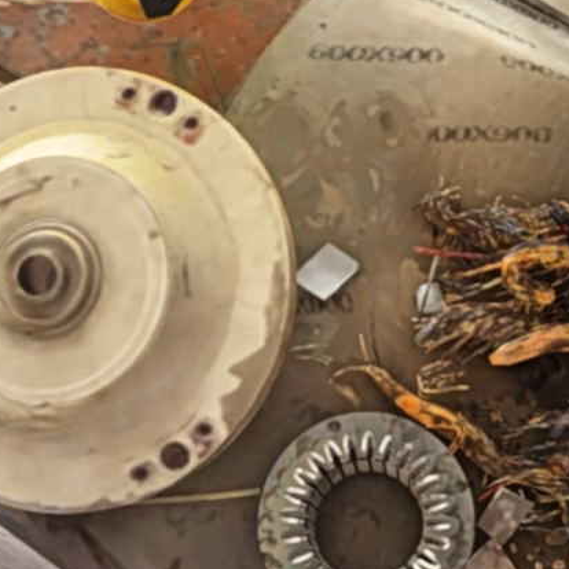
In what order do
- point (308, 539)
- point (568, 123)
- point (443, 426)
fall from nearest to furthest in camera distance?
point (308, 539), point (443, 426), point (568, 123)

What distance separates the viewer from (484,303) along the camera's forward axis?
0.460 metres

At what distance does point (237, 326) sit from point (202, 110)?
0.099 metres

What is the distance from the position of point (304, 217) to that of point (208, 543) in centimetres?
16.9

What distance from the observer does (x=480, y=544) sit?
1.378ft

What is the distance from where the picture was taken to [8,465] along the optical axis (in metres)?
0.428

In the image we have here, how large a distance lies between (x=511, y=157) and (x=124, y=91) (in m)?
0.198

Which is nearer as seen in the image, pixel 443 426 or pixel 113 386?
pixel 113 386

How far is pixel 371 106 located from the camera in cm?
50.1

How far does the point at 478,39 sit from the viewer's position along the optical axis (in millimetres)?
510

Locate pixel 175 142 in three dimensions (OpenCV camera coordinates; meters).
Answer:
(-0.049, -0.065, 0.426)

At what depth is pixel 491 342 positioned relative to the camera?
17.38 inches

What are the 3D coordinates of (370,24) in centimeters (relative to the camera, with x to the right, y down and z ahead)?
(4.9, -14.8, 52.2)

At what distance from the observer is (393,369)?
454 millimetres

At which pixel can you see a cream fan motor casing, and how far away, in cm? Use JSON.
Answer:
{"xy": [10, 352], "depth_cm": 41.2}

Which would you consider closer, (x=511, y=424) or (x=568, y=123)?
(x=511, y=424)

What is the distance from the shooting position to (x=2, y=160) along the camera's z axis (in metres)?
0.443

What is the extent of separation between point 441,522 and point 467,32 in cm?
27.0
